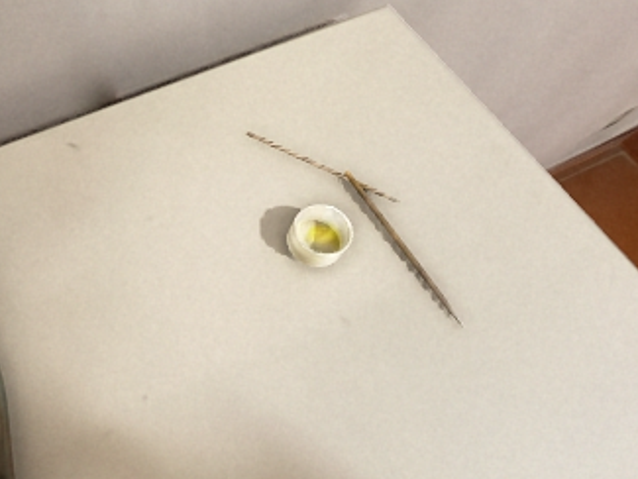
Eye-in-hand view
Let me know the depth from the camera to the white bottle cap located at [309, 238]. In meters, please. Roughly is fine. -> 0.29
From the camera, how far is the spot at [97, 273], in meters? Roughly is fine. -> 0.24
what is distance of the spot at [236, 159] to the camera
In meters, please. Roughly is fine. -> 0.30
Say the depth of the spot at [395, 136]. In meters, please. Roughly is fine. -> 0.34
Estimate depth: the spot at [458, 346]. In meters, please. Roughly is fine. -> 0.29
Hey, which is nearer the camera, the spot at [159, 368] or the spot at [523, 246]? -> spot at [159, 368]
